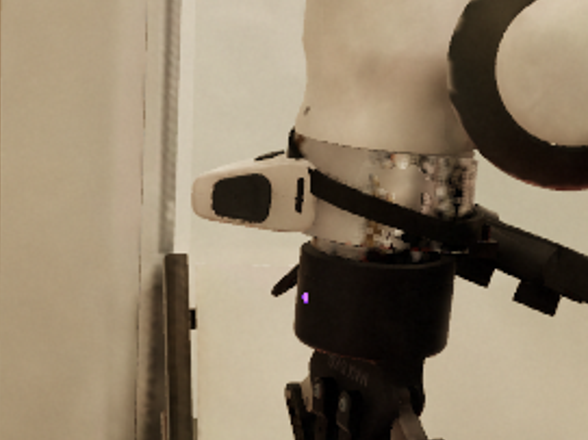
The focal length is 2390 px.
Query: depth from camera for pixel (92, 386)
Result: 227.3 centimetres
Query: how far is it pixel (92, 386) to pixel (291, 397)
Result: 110.4 centimetres
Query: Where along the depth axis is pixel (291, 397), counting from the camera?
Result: 118.7 centimetres
